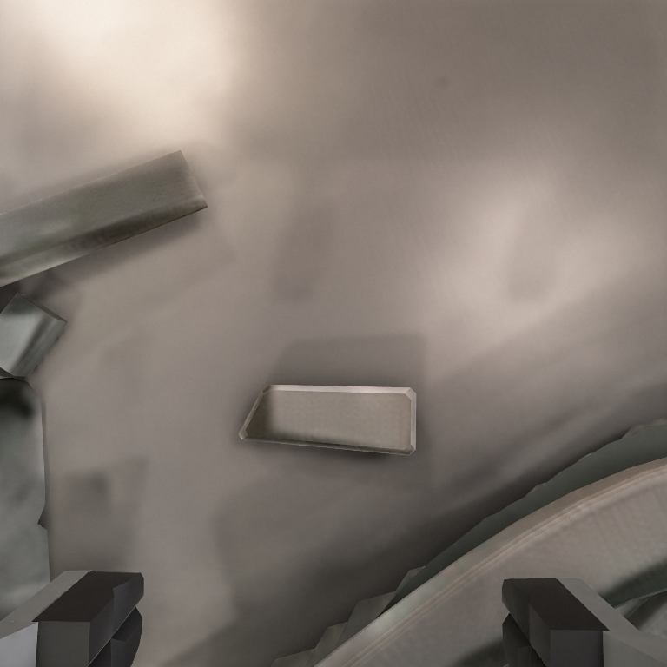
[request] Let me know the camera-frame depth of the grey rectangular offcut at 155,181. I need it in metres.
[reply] 0.136
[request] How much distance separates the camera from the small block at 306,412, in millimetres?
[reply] 124
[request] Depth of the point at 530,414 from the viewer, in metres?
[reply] 0.139
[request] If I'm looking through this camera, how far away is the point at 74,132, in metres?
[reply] 0.152
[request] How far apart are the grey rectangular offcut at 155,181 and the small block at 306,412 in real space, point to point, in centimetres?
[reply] 10.0
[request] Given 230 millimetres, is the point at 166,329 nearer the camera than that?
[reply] yes
